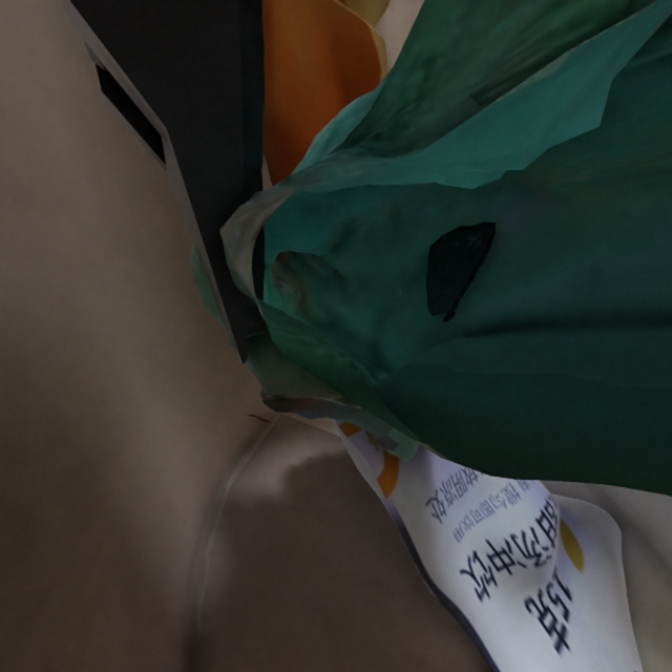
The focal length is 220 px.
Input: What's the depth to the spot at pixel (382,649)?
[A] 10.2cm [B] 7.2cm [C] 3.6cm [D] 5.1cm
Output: [B]
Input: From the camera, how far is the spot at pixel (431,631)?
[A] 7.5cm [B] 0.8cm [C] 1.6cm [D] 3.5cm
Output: [A]
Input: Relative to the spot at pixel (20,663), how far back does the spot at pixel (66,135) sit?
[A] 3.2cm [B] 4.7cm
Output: [A]
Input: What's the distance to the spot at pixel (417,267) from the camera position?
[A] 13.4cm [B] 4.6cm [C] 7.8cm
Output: [C]
